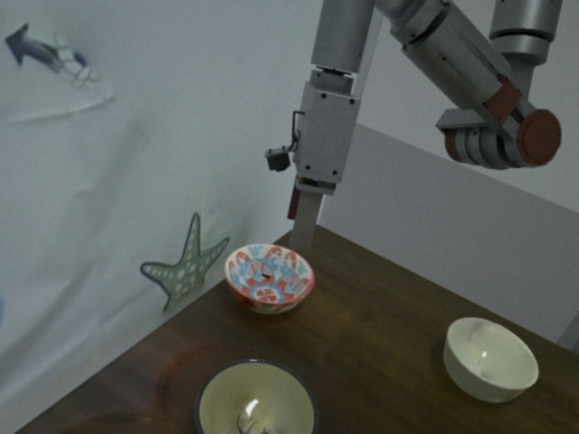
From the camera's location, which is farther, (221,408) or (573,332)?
(573,332)

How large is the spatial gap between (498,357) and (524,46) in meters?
0.402

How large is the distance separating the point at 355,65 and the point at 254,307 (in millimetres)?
306

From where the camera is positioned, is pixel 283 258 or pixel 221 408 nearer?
pixel 221 408

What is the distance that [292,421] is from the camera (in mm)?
456

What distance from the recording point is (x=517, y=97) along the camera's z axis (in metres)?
0.552

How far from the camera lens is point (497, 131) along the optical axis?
571 mm

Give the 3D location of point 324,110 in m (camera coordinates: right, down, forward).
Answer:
(0.032, -0.098, 0.420)

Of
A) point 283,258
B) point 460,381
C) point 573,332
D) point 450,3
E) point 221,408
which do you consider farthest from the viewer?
point 573,332

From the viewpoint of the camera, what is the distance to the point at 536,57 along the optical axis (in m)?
0.601

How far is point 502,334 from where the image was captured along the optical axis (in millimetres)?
580

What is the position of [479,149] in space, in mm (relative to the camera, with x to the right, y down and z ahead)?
(258, -92, 620)

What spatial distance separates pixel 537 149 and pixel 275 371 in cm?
42.0

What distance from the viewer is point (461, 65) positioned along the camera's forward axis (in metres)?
0.501

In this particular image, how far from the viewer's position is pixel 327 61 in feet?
1.495

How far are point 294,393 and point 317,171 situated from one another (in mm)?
226

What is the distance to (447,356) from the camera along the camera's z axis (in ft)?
1.785
